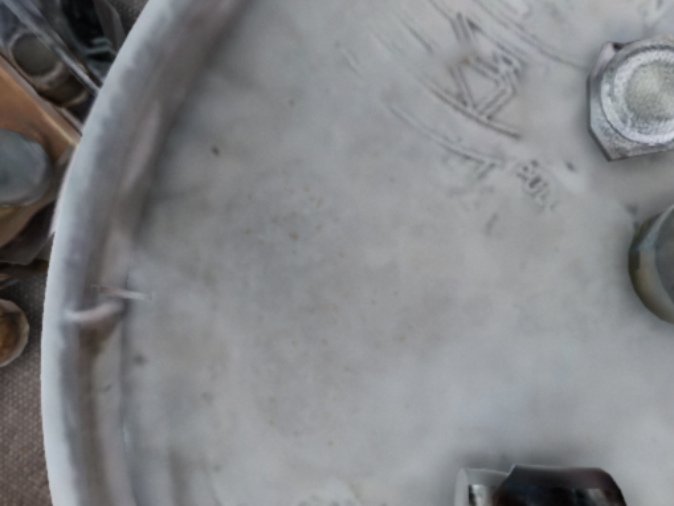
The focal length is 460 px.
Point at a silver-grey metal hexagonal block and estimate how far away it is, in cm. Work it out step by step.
Position in the image: (620, 102)
Opposite edges: (636, 39), (652, 154)
Size in the image = √((652 − 636)² + (154 − 39)²) = 116 px
Actual size ≈ 3.9 cm
Distance from the camera = focal length × actual size / size in the image = 460 × 3.9 / 116 = 15.5 cm
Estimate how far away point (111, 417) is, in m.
0.16
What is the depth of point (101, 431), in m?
0.15
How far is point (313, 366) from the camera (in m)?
0.16
